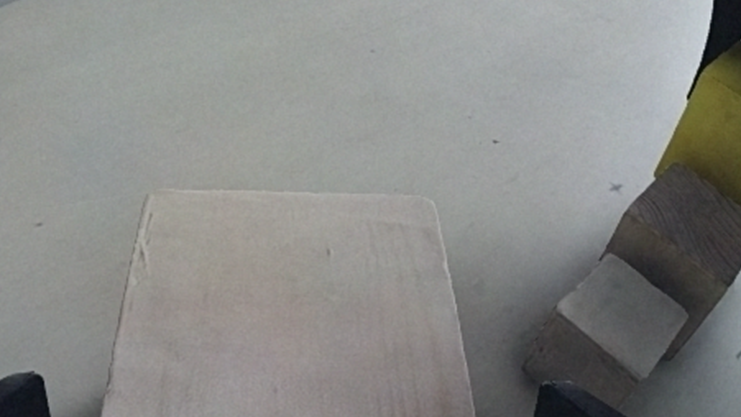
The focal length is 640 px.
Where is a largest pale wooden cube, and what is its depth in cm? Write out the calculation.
Position in the image: (314, 307)
Endpoints: (108, 375), (469, 385)
Apparent span = √((469 − 108)² + (385 − 375)²) = 361 px
Physical span ≈ 7.8 cm
Distance from the camera = focal length × physical span ÷ apparent span = 640 × 7.8 ÷ 361 = 13.8 cm
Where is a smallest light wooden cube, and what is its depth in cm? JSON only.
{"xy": [626, 342], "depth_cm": 18.7}
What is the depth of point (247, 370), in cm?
13.5
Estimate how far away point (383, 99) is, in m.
0.337
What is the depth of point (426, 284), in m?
0.152
